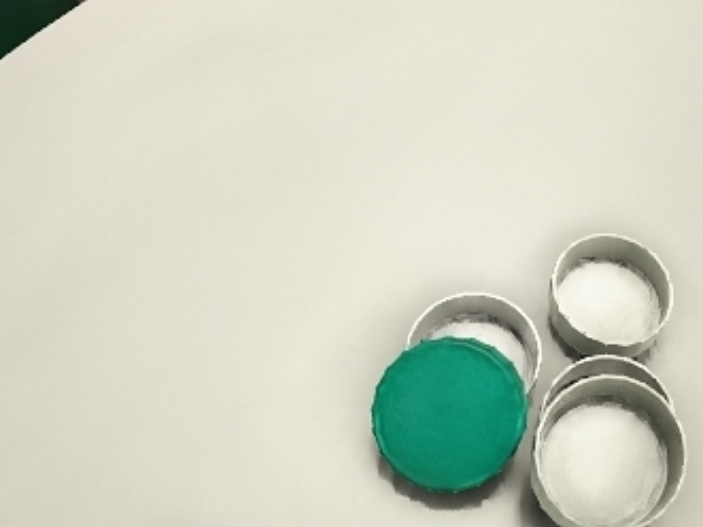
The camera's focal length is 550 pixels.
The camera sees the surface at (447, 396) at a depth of fourteen centimetres.
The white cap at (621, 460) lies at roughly twelve centimetres from the camera.
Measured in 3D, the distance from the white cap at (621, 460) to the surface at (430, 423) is five centimetres.
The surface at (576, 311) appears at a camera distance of sixteen centimetres.
